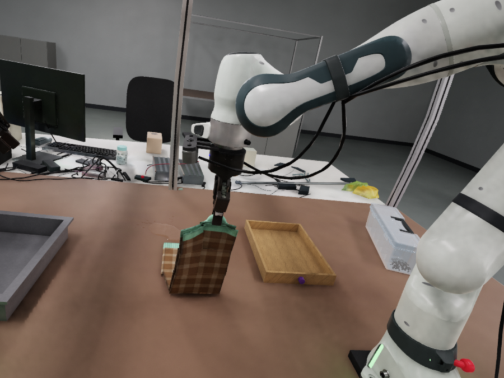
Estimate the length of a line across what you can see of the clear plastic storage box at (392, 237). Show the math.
Actual span ~ 14.6 cm
Edge pixels: (375, 246), (411, 229)
Span in the image = sqrt((411 - 375)**2 + (246 - 229)**2) = 40 px
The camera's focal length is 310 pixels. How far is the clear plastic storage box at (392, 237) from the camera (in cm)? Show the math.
Depth = focal length * actual span / span in the image = 310 * 14.6 / 40 = 113.2 cm
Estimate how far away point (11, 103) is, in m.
1.674
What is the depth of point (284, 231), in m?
1.280
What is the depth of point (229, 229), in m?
0.734
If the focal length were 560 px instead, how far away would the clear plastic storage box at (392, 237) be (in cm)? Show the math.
Depth = focal length * actual span / span in the image = 560 * 14.6 / 40 = 204.4 cm
